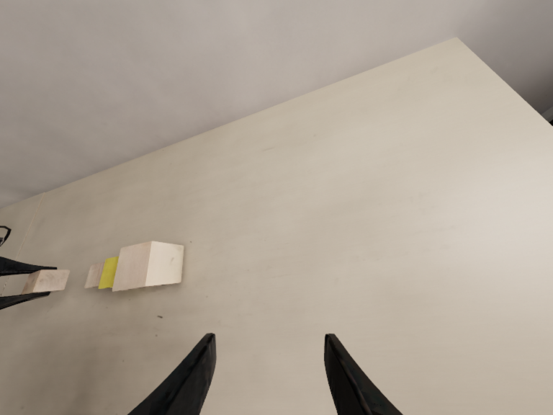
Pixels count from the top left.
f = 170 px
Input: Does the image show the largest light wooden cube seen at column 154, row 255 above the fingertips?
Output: yes
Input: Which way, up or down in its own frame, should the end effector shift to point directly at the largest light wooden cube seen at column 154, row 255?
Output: down
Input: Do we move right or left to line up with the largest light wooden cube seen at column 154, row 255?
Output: left
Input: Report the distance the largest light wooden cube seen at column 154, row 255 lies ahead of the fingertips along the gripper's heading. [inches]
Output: 8.2
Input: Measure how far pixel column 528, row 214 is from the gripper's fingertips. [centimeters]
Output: 40.3
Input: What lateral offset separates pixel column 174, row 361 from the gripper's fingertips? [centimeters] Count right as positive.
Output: -18.6
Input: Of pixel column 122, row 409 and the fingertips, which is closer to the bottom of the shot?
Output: pixel column 122, row 409
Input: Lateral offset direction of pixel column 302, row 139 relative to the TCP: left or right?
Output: right
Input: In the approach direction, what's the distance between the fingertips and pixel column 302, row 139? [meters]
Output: 0.314
